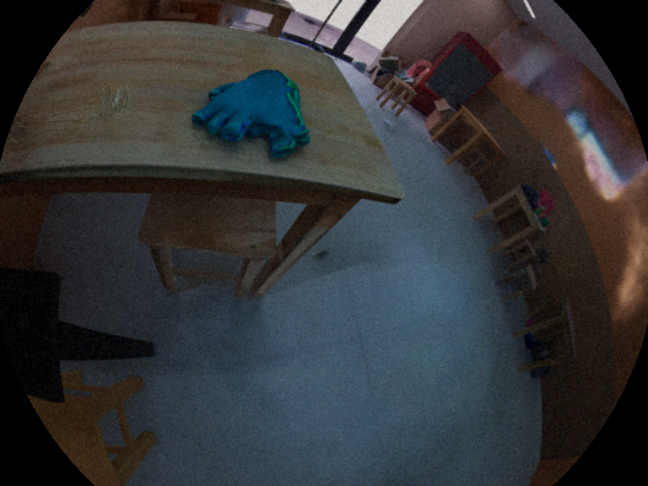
> Estimate the real-world distance between the stool @ 246,219 and the blue glove @ 236,102. Round it.
Taking depth into account, the stool @ 246,219 and the blue glove @ 236,102 are 35 cm apart.
> Give me the range from the camera to the stool @ 246,219. Round it.
The camera sees the stool @ 246,219 at a depth of 55 cm.
> How far is the blue glove @ 236,102 from where the picture was taken? Round it.
In this image, the depth of the blue glove @ 236,102 is roughly 22 cm.
> Is it pixel 124,106 or pixel 246,68 that's closer to the camera?
Between pixel 124,106 and pixel 246,68, the one closer to the camera is pixel 124,106.
> Give me the range from the camera to pixel 152,73. Round it.
Pixel 152,73 has a depth from the camera of 22 cm.
> From this vantage point, how far off is pixel 180,100? Round it.
The depth of pixel 180,100 is 23 cm.
> Tell me the distance from the viewpoint to pixel 246,99. Round it.
The estimated depth of pixel 246,99 from the camera is 23 cm.
> Is pixel 207,141 more distant from the camera than 10 cm?
yes
